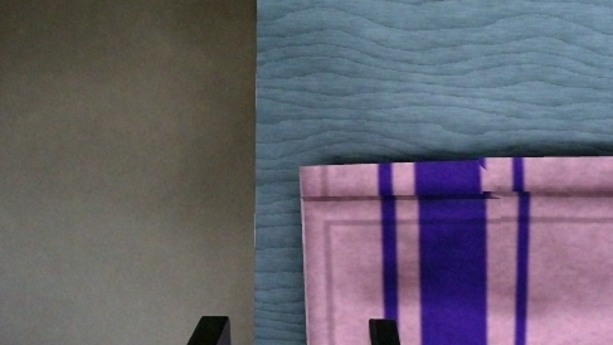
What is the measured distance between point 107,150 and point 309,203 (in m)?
0.156

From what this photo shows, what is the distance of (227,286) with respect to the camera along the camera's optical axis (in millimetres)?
307

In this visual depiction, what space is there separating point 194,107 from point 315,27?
0.384 feet

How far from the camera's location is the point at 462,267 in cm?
18.4

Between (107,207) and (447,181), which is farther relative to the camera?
(107,207)

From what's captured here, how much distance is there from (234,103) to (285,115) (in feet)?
0.323

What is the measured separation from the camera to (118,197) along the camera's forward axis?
12.29 inches

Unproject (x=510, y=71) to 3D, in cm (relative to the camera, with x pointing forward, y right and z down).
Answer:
(19.0, 6.2, -3.1)

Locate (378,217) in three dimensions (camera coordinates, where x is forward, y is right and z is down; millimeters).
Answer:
(187, 21, 13)

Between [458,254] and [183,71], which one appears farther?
[183,71]

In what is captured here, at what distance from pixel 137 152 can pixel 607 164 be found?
0.695 ft

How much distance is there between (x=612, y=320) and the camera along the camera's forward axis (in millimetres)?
178

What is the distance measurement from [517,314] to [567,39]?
8.3 cm

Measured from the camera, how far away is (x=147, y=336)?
1.039 ft

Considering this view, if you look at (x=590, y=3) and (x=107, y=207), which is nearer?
(x=590, y=3)

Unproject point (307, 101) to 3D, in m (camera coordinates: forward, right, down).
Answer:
(0.202, 0.000, -0.023)

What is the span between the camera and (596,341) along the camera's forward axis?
17.9 cm

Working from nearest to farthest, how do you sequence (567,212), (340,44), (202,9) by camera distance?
(567,212) < (340,44) < (202,9)

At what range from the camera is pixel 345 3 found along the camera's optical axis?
0.645 feet

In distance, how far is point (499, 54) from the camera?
0.190 meters

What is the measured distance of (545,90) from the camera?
188 millimetres

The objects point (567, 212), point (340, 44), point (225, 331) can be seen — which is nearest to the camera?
point (225, 331)

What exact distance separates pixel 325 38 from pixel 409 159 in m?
0.046
